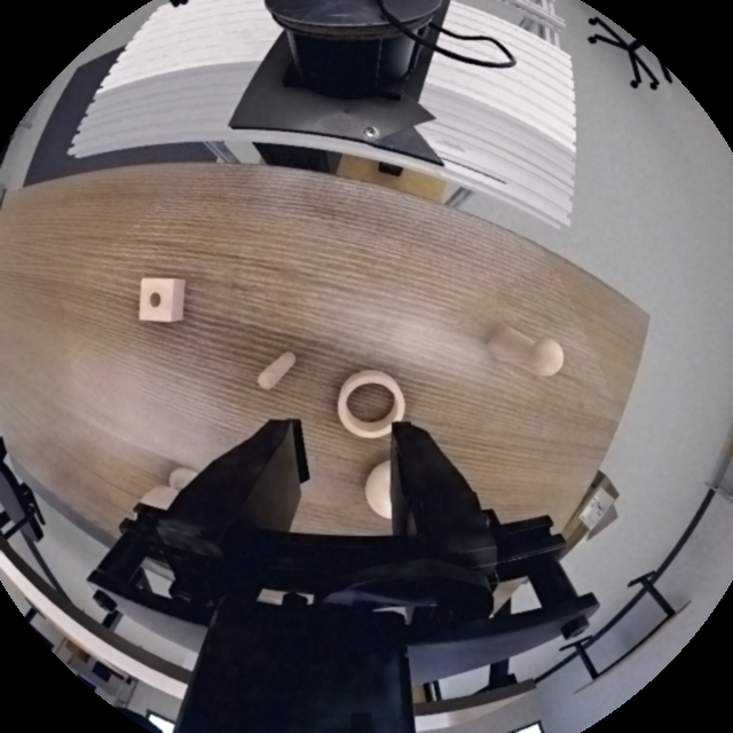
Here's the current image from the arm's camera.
Query: From the camera, how far is the spot at (261, 120)? Report lengths in centimeters. Reply in plain English.
Result: From where the picture was taken, the spot at (261, 120) is about 14.5 cm away.
Query: Estimate the camera's range to the wooden ring located at (376, 376). Report lengths in centimeters. Reply in plain English.
Result: The wooden ring located at (376, 376) is at a depth of 17.1 cm.
Query: Give the depth of the thin wooden dowel located at (273, 378) relative to the camera. Report lengths in centimeters. Reply in plain English.
Result: In this image, the depth of the thin wooden dowel located at (273, 378) is roughly 13.3 cm.
Query: need distance the wooden square block located at (156, 299) to the spot at (450, 458)
Report lengths in centimeters. Reply in plain English.
Result: Going straight from the wooden square block located at (156, 299) to the spot at (450, 458) covers 23.9 cm.
Query: Depth reading at the wooden square block located at (156, 299)? Report lengths in centimeters. Reply in plain English.
Result: Looking through the camera, the wooden square block located at (156, 299) is about 16.1 cm away.
Query: Can you estimate how far the wooden ring located at (376, 376) is from the thin wooden dowel located at (273, 378)? Report lengths in centimeters. Reply in plain English.
Result: distance from the thin wooden dowel located at (273, 378) to the wooden ring located at (376, 376) is roughly 6.2 cm
Query: depth from camera for the spot at (370, 276)
Report lengths in centimeters. Reply in plain English.
Result: Looking through the camera, the spot at (370, 276) is about 17.2 cm away.
Query: What is the distance between the camera and the spot at (357, 354)? Report lengths in centimeters. Reply in plain English.
Result: In this image, the depth of the spot at (357, 354) is roughly 18.3 cm.
